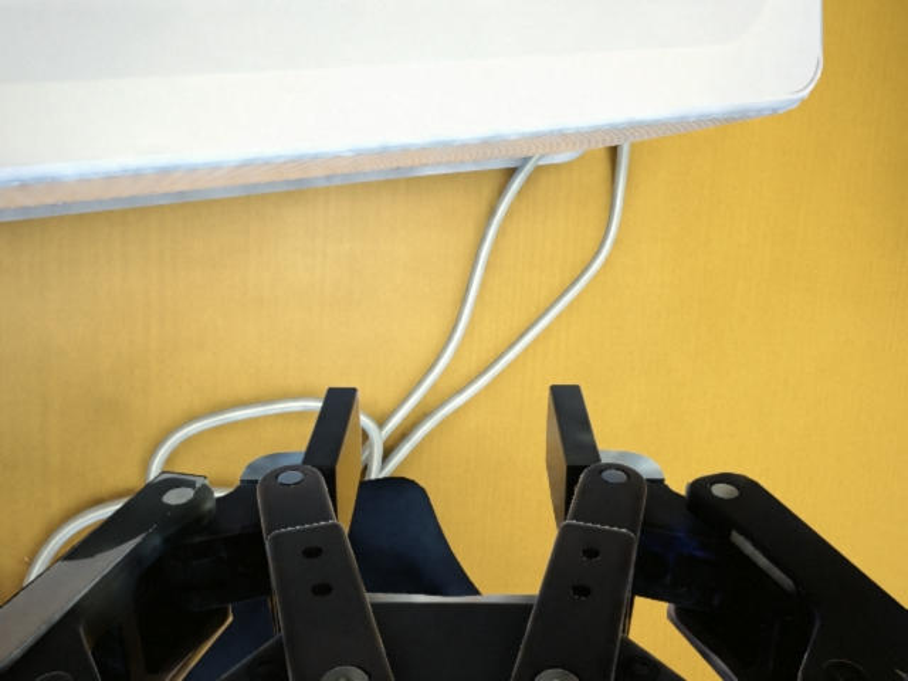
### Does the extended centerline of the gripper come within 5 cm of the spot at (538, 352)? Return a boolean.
false

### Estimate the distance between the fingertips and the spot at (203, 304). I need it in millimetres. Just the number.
208

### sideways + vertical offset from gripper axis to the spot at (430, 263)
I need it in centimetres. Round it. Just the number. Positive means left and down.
(+1, +3)

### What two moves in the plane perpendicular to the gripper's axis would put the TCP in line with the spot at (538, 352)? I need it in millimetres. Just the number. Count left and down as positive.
(-45, +81)

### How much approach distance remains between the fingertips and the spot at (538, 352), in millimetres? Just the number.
229

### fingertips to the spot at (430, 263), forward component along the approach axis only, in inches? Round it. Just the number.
9

